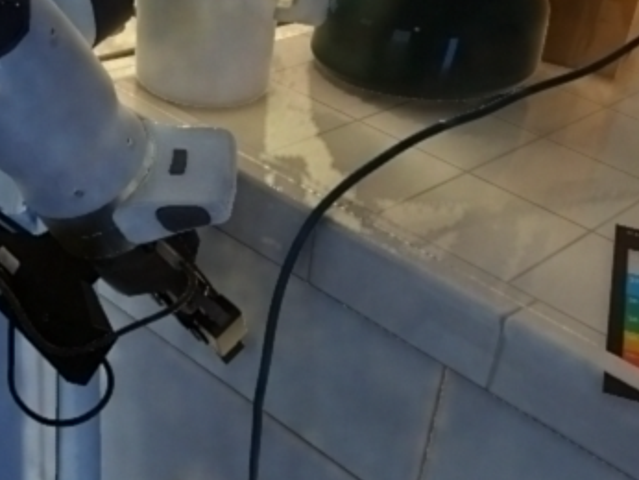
- depth of the surface at (298, 235)
Measure in mm. Format: JSON
- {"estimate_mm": 703}
- From the camera, how far is the surface at (165, 120), in mm? Format: JSON
- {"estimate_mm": 810}
- distance from camera to the surface at (604, 167), in mm? Format: JSON
- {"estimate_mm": 839}
- I'm trying to figure out if the surface at (87, 21) or the surface at (545, 48) is closer to the camera. Which? Format: JSON
- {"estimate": "surface at (87, 21)"}
- Distance of the surface at (300, 146) from the lens, in mm? Format: JSON
- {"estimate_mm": 806}
